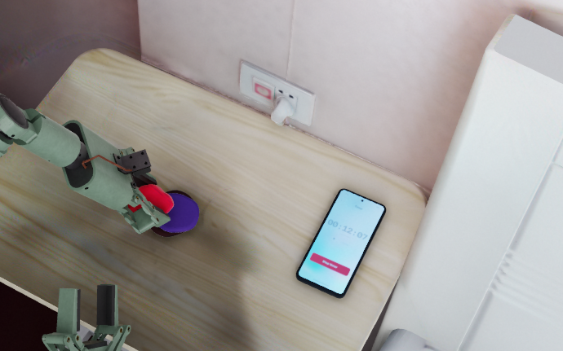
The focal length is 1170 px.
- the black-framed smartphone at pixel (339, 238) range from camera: 166 cm
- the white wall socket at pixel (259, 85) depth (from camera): 172 cm
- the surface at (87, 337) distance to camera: 229 cm
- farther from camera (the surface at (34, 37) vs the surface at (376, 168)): the surface at (34, 37)
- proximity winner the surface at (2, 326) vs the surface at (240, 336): the surface at (240, 336)
